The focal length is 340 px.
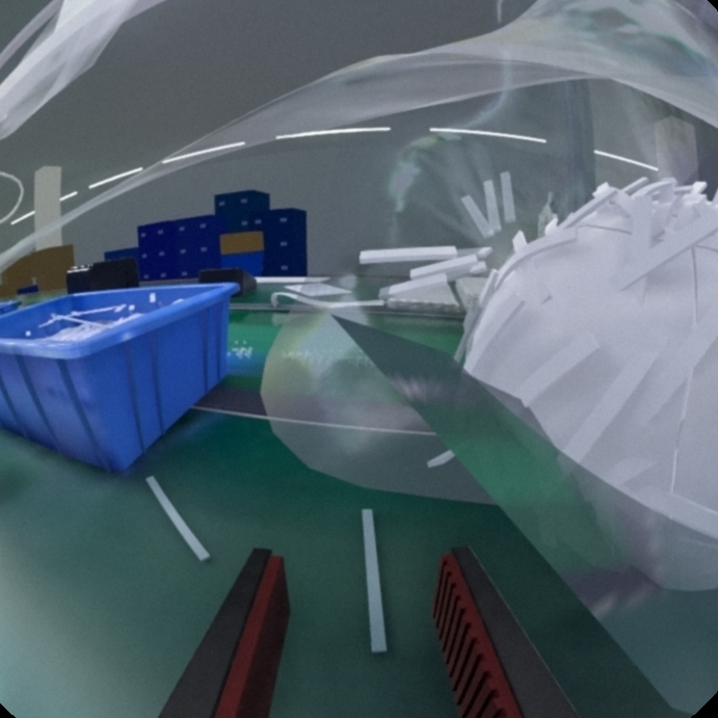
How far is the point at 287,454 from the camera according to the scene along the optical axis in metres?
0.184

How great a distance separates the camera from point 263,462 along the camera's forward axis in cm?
17.6

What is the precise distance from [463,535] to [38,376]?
22.8 cm

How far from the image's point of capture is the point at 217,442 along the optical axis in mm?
192

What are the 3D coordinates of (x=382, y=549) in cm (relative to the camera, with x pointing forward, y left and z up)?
(12.3, -1.0, -7.6)

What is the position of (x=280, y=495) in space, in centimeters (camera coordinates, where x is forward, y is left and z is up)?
(15.2, 3.7, -6.5)

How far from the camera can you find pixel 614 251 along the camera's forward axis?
63 millimetres

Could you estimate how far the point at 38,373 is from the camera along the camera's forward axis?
5.08 inches

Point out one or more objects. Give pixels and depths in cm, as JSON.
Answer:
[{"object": "white rod", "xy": [373, 589], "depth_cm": 10.2}]

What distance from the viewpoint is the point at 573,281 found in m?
0.066

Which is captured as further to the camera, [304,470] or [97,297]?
[97,297]

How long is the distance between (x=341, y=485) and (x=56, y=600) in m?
0.143

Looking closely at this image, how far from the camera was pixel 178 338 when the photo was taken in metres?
0.203

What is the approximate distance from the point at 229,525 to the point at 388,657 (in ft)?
0.284

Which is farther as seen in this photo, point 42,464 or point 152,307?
point 152,307

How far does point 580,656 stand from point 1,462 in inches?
12.50

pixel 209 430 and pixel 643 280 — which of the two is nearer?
pixel 643 280

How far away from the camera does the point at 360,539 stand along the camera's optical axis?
0.128m
